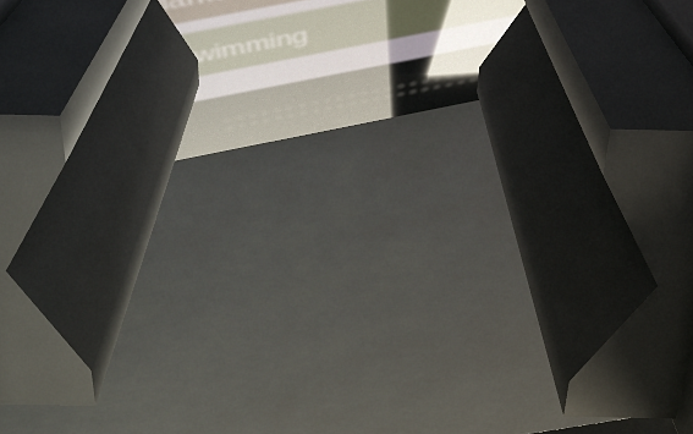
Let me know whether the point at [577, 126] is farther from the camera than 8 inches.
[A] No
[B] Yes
A
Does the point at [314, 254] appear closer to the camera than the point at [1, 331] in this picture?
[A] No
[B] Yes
A
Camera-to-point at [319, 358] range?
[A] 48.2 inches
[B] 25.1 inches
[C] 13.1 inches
C
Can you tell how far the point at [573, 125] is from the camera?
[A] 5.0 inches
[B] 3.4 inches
B
